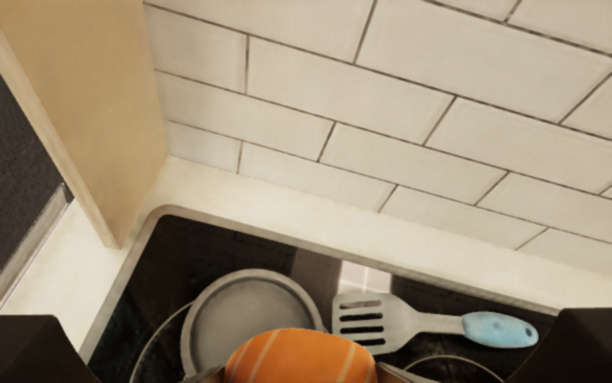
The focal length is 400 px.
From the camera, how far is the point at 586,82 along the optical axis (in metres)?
0.165

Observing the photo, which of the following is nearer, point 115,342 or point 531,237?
point 115,342

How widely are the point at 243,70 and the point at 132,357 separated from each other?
15.2 centimetres

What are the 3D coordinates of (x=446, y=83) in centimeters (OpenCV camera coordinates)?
(6.3, -4.8, 17.9)

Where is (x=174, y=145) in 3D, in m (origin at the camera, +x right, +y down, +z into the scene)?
(-0.086, -0.030, 0.260)

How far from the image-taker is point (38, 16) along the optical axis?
0.394ft

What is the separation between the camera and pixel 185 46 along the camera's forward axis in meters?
0.192

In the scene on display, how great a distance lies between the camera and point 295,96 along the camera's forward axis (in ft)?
0.668

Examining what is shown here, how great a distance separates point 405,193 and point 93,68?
181mm

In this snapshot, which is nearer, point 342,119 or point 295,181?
point 342,119

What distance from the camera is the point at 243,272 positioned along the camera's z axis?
0.200 meters

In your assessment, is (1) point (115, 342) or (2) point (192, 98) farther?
(2) point (192, 98)

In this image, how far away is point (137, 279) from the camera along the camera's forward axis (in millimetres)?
218

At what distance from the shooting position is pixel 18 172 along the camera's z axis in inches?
15.68

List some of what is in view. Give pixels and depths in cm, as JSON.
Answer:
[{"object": "spatula", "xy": [483, 326], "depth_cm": 22.5}]

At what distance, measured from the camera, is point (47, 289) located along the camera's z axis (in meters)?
0.211

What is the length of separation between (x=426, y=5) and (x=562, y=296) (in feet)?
0.716

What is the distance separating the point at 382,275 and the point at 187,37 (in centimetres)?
17.0
